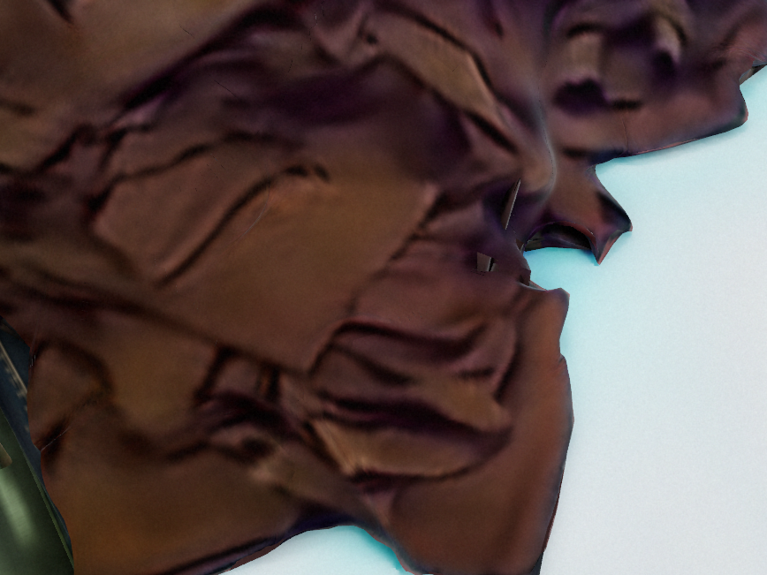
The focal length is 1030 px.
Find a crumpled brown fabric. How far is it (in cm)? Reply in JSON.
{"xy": [374, 116], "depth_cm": 39.3}
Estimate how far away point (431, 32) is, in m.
0.397
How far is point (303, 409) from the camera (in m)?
0.366
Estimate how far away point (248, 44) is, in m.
0.399
